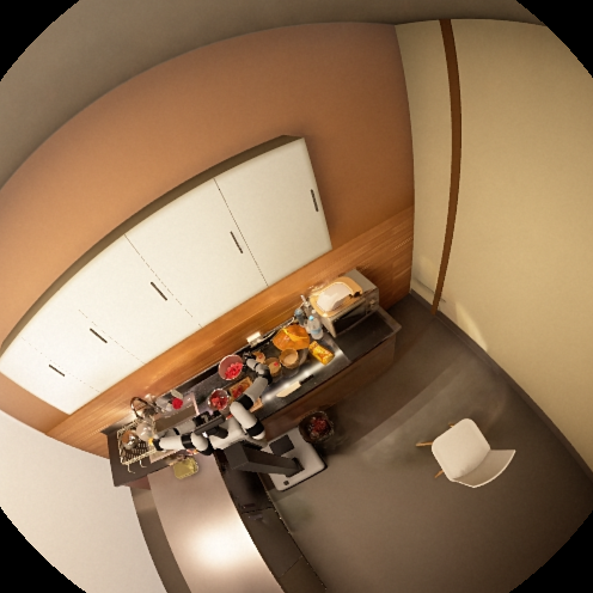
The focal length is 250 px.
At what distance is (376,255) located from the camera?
2111mm

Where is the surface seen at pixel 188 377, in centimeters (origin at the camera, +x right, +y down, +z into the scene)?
(-89.2, 66.6, 187.8)

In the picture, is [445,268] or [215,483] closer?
[215,483]

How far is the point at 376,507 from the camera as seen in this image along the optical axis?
5.015ft

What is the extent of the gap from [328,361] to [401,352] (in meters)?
1.075

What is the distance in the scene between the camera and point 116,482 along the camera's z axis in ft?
4.678

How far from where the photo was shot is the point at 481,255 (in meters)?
1.565

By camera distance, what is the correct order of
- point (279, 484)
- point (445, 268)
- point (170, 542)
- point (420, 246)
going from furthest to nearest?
point (420, 246), point (445, 268), point (279, 484), point (170, 542)

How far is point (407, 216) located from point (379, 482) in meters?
2.344

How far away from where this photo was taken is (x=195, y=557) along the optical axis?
954mm

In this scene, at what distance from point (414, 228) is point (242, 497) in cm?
269.9

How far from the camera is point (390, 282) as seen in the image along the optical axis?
249.2cm

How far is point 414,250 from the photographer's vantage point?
2346 mm

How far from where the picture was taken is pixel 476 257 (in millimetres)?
1624

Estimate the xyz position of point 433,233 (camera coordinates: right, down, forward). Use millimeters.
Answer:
(1210, -553, 1957)

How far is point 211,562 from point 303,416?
147.6 cm

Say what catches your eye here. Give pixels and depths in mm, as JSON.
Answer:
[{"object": "whitish dish", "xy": [331, 292], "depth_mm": 1866}, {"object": "chair", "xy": [466, 454], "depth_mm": 1271}, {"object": "grey machine", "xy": [338, 325], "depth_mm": 1799}]

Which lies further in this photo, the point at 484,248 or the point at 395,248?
the point at 395,248
